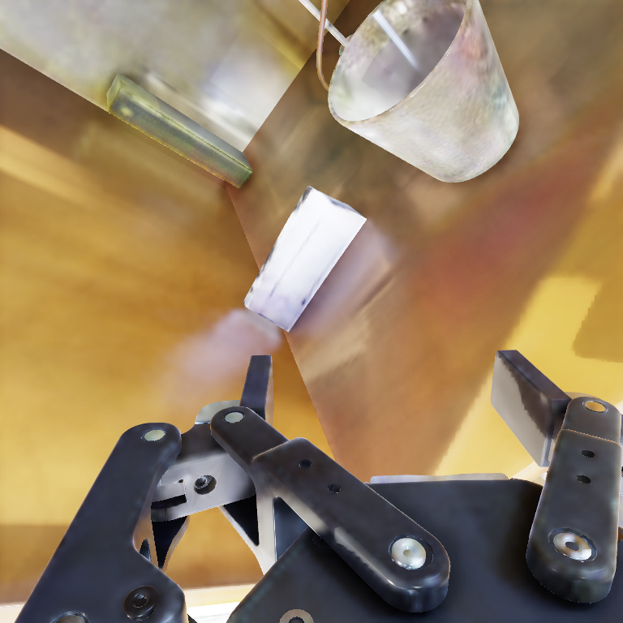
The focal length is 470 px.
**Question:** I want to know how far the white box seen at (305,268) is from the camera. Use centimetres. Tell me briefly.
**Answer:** 30 centimetres, roughly.

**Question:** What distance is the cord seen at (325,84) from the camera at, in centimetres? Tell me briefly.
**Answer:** 35 centimetres.

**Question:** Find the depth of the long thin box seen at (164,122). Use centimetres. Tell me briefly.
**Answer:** I'd say 37 centimetres.

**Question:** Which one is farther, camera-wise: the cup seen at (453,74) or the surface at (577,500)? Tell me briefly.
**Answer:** The cup seen at (453,74) sits farther back.

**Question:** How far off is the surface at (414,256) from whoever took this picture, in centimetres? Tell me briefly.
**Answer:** Maybe 26 centimetres.

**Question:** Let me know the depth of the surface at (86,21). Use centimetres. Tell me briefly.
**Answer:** It's 35 centimetres away.

